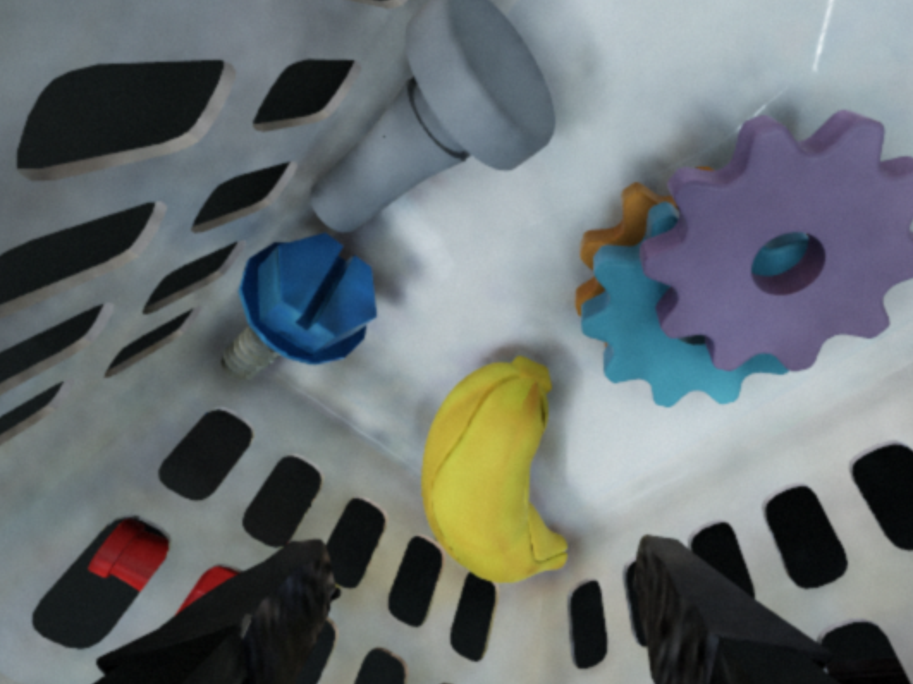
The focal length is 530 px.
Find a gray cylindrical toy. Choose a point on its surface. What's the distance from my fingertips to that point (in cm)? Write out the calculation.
Where the fingertips would meet: pixel (485, 557), depth: about 10.4 cm
Gray cylindrical toy: pixel (453, 114), depth: about 9.0 cm
Ahead = object depth - fingertip depth = 9.0 - 10.4 = -1.4 cm
Right of the fingertips: about -0.5 cm
Down from the fingertips: about -8.1 cm
Total distance = sqrt(ahead^2 + right^2 + down^2) = sqrt((-1.4)^2 + (-0.5)^2 + (-8.1)^2) = 8.2 cm
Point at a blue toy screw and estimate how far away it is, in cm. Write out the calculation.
Pixel: (300, 303)
Edge pixels: (280, 242), (306, 364)
Size in the image = sqrt((306 - 280)^2 + (364 - 242)^2) = 125 px
Real size: about 2.9 cm
Depth = focal length * real size / size in the image = 530 * 2.9 / 125 = 12.3 cm
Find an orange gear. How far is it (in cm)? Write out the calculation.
Pixel: (635, 229)
Edge pixels: (581, 257), (657, 194)
Size in the image = sqrt((657 - 581)^2 + (257 - 194)^2) = 99 px
Real size: about 2.2 cm
Depth = focal length * real size / size in the image = 530 * 2.2 / 99 = 11.8 cm
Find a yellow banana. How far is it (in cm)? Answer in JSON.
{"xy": [456, 502], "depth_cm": 14.8}
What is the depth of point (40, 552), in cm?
11.6
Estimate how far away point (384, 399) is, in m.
0.17
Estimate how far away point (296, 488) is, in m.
0.21
